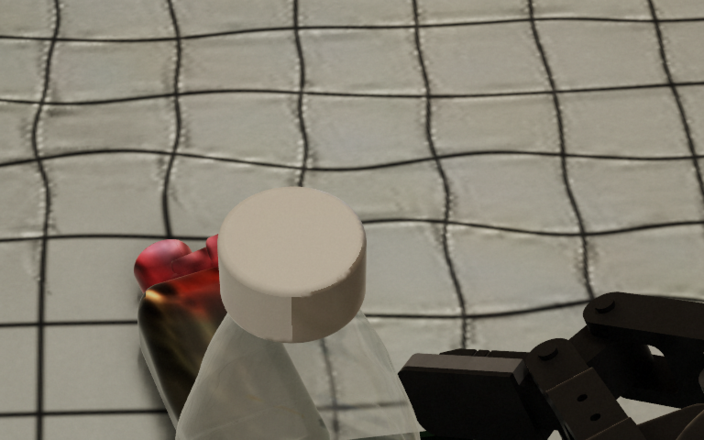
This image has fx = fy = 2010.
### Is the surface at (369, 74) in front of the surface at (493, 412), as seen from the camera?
nope

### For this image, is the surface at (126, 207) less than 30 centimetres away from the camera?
nope

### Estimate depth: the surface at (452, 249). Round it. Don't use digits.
seventy-three centimetres

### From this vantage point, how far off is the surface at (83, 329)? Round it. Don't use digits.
seventy-one centimetres

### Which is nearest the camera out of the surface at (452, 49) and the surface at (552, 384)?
the surface at (552, 384)

